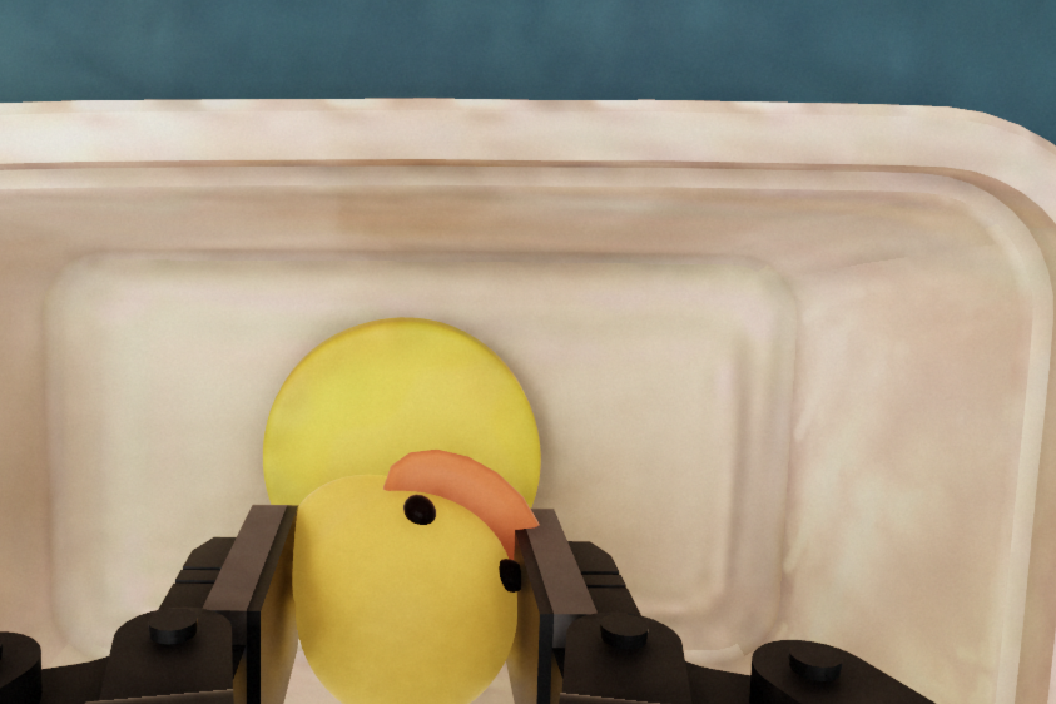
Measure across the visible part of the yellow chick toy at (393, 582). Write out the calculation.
Real size ≈ 3.1 cm
Endpoints: (293, 561), (517, 608)
Size in pixels = √((517 − 293)² + (608 − 561)²) = 229 px
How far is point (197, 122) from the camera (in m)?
0.125
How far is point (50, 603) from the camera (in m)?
0.185
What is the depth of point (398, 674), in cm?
12.3
